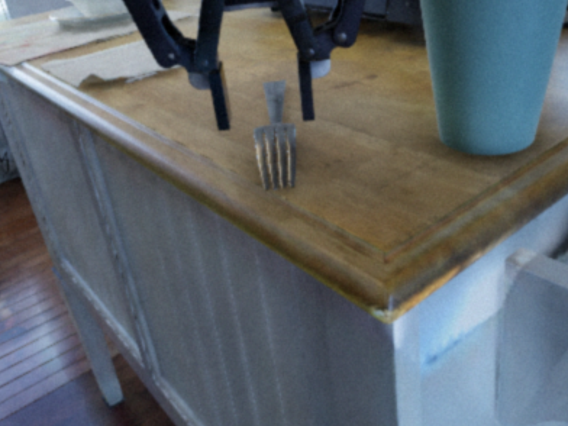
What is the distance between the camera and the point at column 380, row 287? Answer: About 0.242 m.
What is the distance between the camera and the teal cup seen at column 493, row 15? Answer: About 0.272 m.
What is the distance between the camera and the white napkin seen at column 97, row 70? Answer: About 0.592 m.
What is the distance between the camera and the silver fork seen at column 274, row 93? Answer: About 0.461 m.
